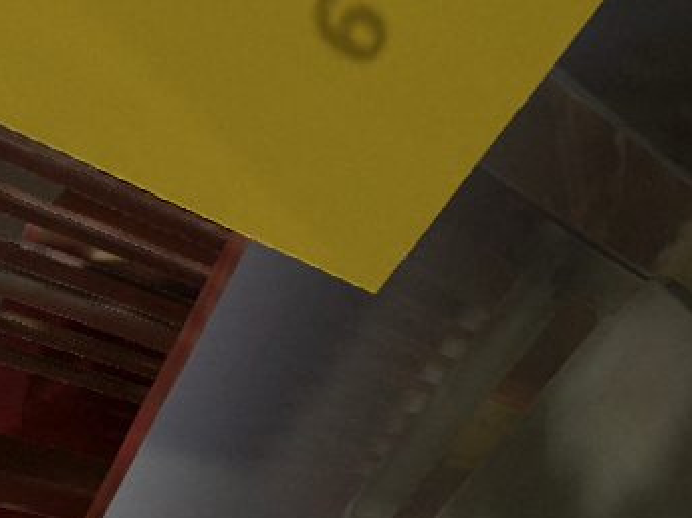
Depth estimate for the spot at pixel (323, 178), please. 3.1 in.
Say the depth of the spot at pixel (132, 73). About 2.9 in.
which one is more distant the spot at pixel (87, 406) or the spot at pixel (285, 154) My answer is the spot at pixel (87, 406).
